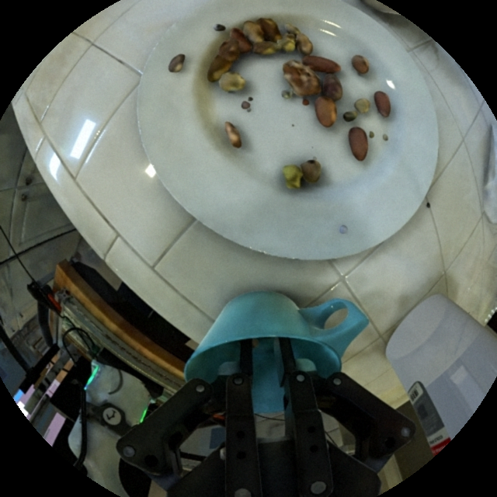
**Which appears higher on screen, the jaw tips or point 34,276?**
point 34,276

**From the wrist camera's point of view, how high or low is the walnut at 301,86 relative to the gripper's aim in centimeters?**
up: 16.2 cm

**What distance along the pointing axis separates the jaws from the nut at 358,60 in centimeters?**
1.2 cm

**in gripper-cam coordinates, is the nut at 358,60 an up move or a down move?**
up

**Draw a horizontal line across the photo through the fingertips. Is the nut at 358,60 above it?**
yes

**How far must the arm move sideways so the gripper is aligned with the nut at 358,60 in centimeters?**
right: 6.3 cm

